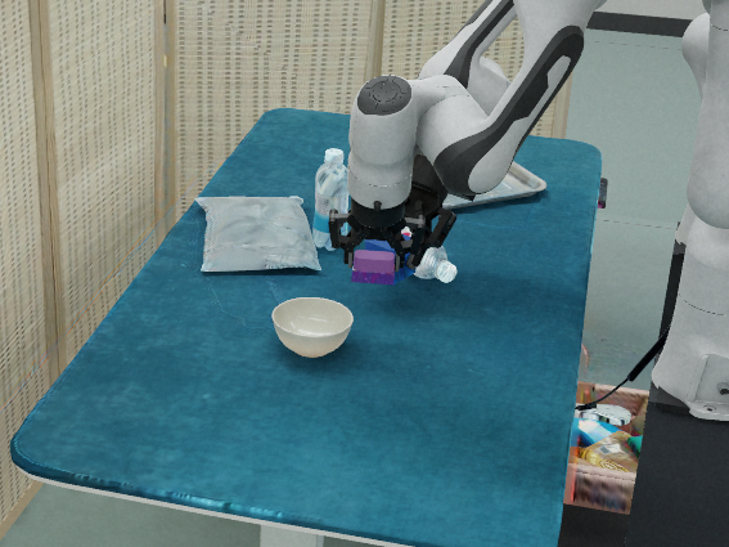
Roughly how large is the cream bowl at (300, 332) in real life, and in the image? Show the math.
True size ≈ 10.8 cm
Edges: (275, 327), (350, 327)
Size in the image = 350 - 275 = 75 px
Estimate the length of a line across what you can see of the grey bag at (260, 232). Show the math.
True size ≈ 18.1 cm
Edges: (204, 234), (311, 232)
Size in the image = √((311 - 204)² + (234 - 232)²) = 107 px
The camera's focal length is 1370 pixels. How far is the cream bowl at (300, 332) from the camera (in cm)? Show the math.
Depth = focal length · true size / size in the image = 1370 · 10.8 / 75 = 197.3 cm
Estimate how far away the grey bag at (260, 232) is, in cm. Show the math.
Depth = focal length · true size / size in the image = 1370 · 18.1 / 107 = 231.7 cm
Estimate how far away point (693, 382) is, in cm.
187.0
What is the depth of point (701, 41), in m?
2.252
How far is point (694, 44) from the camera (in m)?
2.266
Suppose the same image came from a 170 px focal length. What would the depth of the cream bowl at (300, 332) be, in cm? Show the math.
Depth = focal length · true size / size in the image = 170 · 10.8 / 75 = 24.5 cm
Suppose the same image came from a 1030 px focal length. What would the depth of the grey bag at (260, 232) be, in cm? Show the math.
Depth = focal length · true size / size in the image = 1030 · 18.1 / 107 = 174.2 cm
